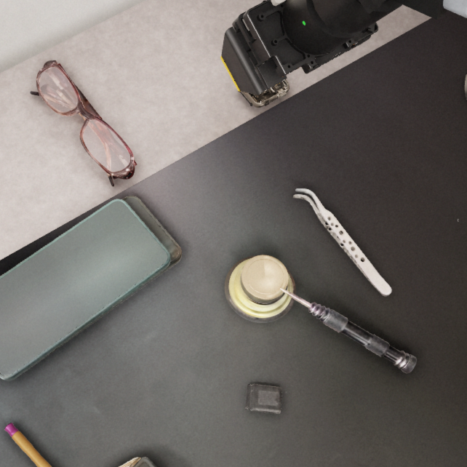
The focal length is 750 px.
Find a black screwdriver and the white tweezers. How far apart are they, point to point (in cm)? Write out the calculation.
Black screwdriver: at (388, 353), depth ≈ 62.7 cm
White tweezers: at (375, 280), depth ≈ 66.9 cm
Difference in the image plane ≈ 5.9 cm
Depth difference = 66.9 − 62.7 = 4.2 cm
Distance = √(difference in the image plane² + depth difference²) = √(5.9² + 4.2²) = 7.2 cm
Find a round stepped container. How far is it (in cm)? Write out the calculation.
Pixel: (265, 305)
Opposite edges: (224, 289), (296, 289)
Apparent span = 296 − 224 = 72 px
True span ≈ 6.3 cm
Distance from the camera = focal length × true span / apparent span = 750 × 6.3 / 72 = 65.6 cm
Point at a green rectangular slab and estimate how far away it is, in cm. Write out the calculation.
Pixel: (78, 289)
Opposite edges: (37, 251), (90, 323)
Apparent span = √((90 − 37)² + (323 − 251)²) = 89 px
True span ≈ 8.0 cm
Distance from the camera = focal length × true span / apparent span = 750 × 8.0 / 89 = 67.4 cm
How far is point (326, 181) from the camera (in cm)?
71.1
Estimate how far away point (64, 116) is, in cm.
72.9
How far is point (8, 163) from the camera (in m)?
0.704
